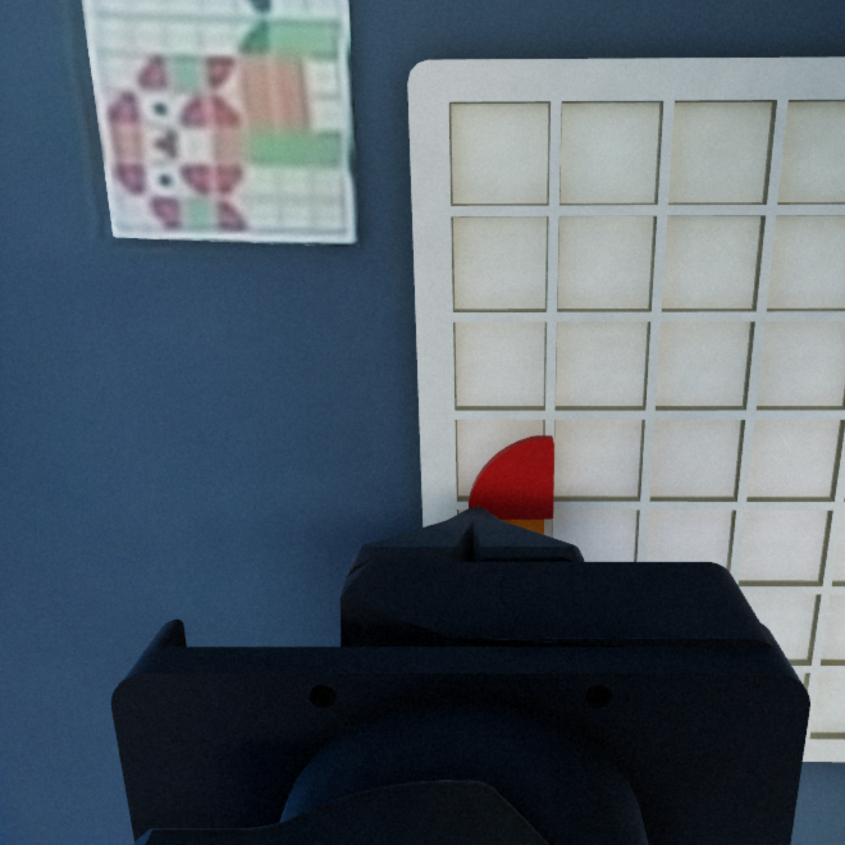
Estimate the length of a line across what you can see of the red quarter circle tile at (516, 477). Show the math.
Actual size ≈ 2.3 cm
Edge pixels: (476, 477), (554, 477)
Apparent size = 554 - 476 = 78 px
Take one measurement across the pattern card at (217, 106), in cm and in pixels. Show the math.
Actual size ≈ 6.8 cm
Edge pixels: (97, 112), (354, 100)
Apparent size = sqrt((354 - 97)^2 + (112 - 100)^2) = 257 px
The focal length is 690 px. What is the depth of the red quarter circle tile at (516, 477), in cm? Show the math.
Depth = focal length * actual size / apparent size = 690 * 2.3 / 78 = 20.3 cm
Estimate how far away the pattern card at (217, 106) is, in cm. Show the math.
Depth = focal length * actual size / apparent size = 690 * 6.8 / 257 = 18.3 cm
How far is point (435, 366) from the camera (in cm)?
19.5
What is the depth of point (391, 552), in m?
0.128
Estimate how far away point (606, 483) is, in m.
0.207
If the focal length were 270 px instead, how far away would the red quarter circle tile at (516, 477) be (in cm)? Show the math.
Depth = focal length * actual size / apparent size = 270 * 2.3 / 78 = 8.0 cm
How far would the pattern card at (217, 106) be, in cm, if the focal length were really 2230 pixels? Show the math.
Depth = focal length * actual size / apparent size = 2230 * 6.8 / 257 = 59.0 cm
